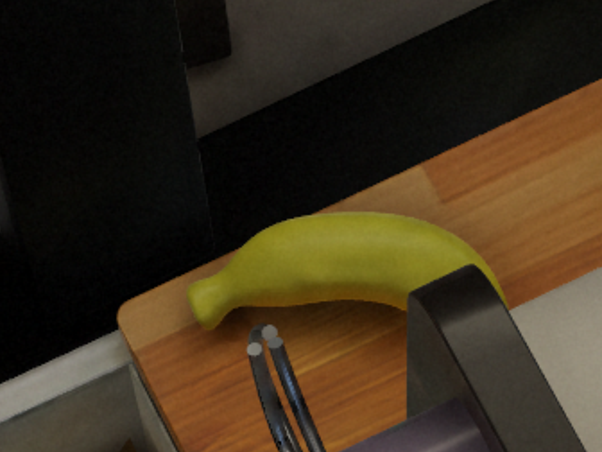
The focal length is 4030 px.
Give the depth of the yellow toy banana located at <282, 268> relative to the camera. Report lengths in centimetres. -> I'd say 120 cm.
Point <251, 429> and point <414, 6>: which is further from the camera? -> Point <414, 6> is the farther one.
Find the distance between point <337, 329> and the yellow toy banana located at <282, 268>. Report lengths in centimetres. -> Best guess: 3 cm.
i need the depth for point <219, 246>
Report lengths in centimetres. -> Approximately 182 cm.
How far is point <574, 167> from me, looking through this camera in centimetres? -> It's roughly 124 cm from the lens.
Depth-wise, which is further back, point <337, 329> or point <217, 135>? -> It's point <217, 135>.
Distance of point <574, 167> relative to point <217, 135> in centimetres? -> Around 61 cm.
